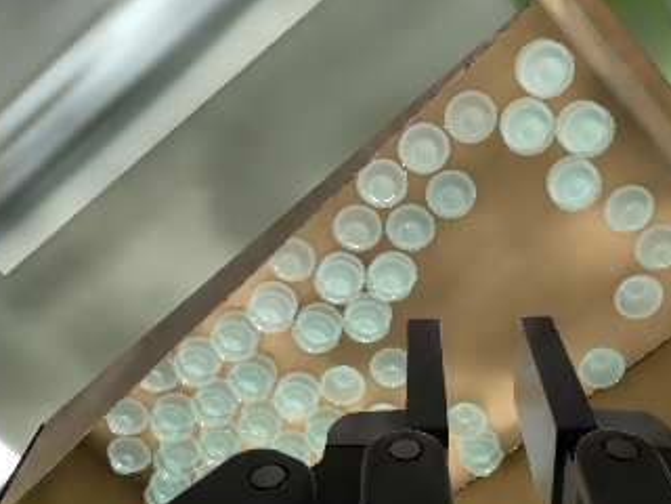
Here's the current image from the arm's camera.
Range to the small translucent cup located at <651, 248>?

The depth is 16.7 cm.

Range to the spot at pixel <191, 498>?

The depth is 8.3 cm.

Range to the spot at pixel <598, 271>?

The depth is 17.6 cm.

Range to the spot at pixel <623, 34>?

The depth is 11.7 cm.

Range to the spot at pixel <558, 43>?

The depth is 15.5 cm.

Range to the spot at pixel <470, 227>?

The depth is 17.5 cm.

